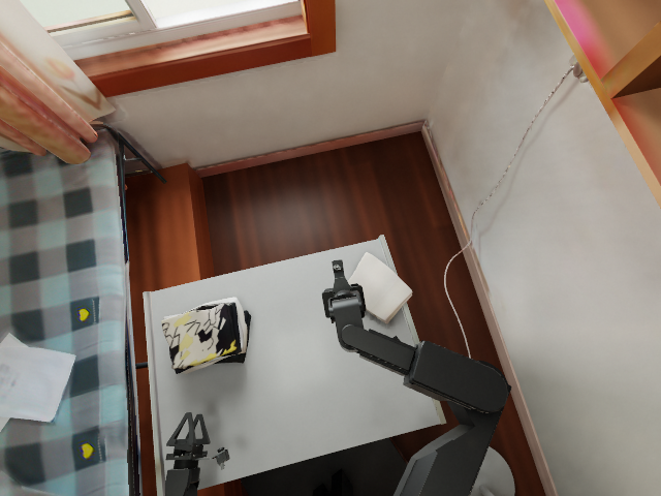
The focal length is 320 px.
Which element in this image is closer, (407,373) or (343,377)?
(407,373)

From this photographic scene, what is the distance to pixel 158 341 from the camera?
40.42 inches

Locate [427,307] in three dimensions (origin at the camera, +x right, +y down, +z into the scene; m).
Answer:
(0.525, 0.323, 1.744)

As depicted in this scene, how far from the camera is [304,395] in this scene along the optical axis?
3.191 ft

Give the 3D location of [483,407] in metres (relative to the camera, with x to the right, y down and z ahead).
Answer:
(0.271, 0.281, 0.566)

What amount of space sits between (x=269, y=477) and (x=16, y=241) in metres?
1.368

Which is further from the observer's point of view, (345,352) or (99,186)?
(99,186)

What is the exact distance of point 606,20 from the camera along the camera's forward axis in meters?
0.613

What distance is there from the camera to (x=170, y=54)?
3.923 feet

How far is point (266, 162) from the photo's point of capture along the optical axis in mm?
1993

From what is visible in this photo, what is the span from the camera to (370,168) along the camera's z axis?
1.971m

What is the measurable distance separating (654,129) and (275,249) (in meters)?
1.586

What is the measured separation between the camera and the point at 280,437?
944mm

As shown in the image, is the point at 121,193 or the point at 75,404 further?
the point at 121,193

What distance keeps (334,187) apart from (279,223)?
1.300 feet

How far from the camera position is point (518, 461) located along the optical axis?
5.060ft

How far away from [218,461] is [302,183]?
1.489 meters
